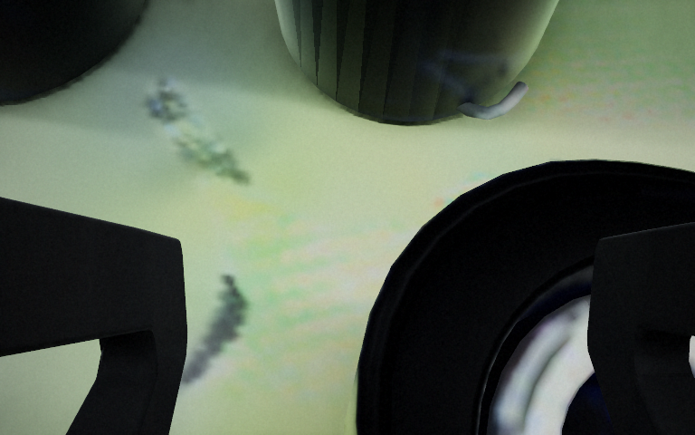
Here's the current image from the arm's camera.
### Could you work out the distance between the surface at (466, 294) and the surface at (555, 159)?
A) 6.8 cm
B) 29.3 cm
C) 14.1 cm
C) 14.1 cm

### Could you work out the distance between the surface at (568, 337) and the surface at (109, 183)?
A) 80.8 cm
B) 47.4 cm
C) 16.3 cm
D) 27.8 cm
C) 16.3 cm

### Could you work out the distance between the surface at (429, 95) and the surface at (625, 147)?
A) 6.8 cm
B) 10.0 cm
A) 6.8 cm

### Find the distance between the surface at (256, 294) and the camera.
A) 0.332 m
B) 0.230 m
B) 0.230 m

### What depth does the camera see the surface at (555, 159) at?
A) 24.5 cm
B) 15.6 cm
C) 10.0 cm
A) 24.5 cm

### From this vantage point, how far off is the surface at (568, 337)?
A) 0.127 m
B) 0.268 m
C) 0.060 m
A) 0.127 m

